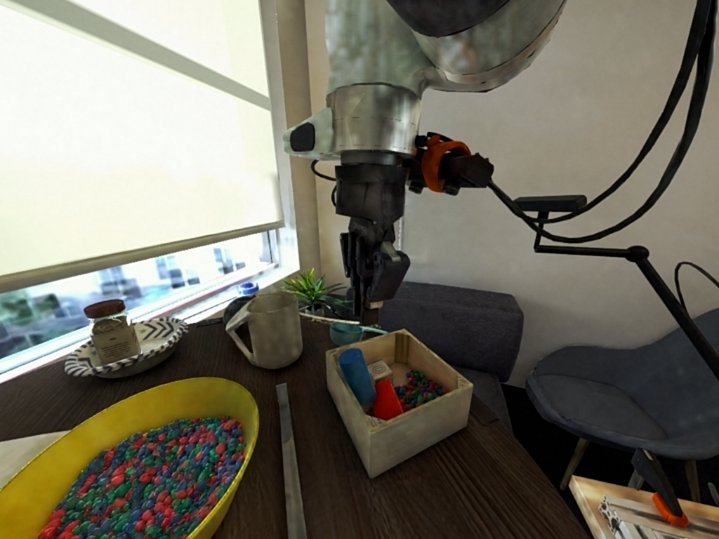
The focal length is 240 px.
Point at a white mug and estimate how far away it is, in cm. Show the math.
Position in the image: (276, 327)
Edge pixels: (259, 295), (267, 368)
Apparent size = sqrt((267 - 259)**2 + (368 - 295)**2) = 73 px
True size ~ 11.8 cm
Depth = focal length * true size / apparent size = 240 * 11.8 / 73 = 38.8 cm
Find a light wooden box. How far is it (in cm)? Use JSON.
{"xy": [403, 431], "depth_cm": 24.0}
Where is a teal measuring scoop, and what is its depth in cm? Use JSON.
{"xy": [352, 333], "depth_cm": 41.4}
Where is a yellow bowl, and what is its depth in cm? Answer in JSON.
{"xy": [95, 434], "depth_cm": 22.9}
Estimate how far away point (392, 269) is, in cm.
21.5
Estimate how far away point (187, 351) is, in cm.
43.5
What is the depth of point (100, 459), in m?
0.225
